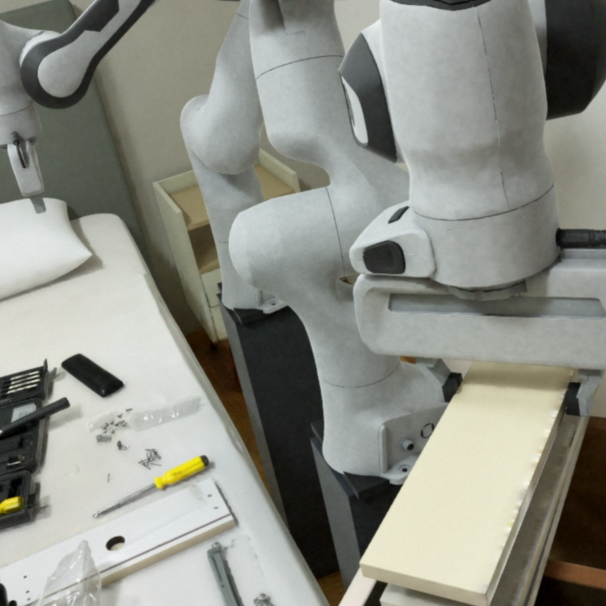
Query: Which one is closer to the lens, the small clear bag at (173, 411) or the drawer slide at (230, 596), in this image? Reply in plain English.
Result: The drawer slide.
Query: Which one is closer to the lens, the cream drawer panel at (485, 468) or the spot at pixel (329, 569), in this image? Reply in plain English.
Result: The cream drawer panel at (485, 468).
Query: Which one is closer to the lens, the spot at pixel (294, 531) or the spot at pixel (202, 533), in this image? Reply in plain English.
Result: The spot at pixel (202, 533).
